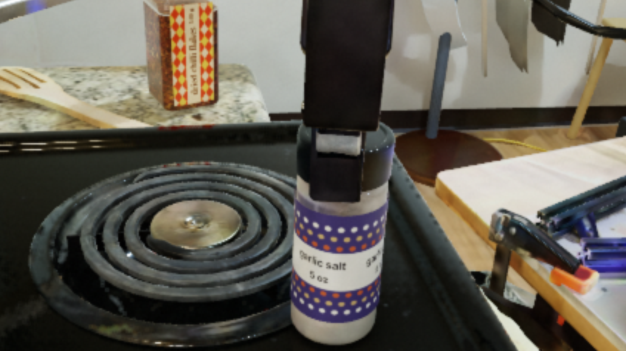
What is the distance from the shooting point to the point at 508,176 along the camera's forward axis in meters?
0.900

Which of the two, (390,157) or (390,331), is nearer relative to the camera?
(390,157)

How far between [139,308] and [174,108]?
31.3 cm

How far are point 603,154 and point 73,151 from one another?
0.687 m

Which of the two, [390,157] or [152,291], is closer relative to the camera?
[390,157]

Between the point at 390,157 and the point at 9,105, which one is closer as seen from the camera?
the point at 390,157

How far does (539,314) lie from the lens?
2.466 ft

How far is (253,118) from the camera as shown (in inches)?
28.81

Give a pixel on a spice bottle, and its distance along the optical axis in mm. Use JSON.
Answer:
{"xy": [341, 313], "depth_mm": 365}

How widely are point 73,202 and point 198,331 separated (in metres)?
0.148

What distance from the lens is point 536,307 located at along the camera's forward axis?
754 millimetres

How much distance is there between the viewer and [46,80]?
76.1cm

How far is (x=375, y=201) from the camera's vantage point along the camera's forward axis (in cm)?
34.3

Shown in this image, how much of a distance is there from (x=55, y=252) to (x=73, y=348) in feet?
0.271

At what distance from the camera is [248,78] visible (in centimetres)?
81.9

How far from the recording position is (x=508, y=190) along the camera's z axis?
870mm

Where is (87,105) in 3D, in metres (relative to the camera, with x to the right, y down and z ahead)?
(-0.211, -0.066, 0.719)

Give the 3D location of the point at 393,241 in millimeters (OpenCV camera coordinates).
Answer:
(50, 41, 463)
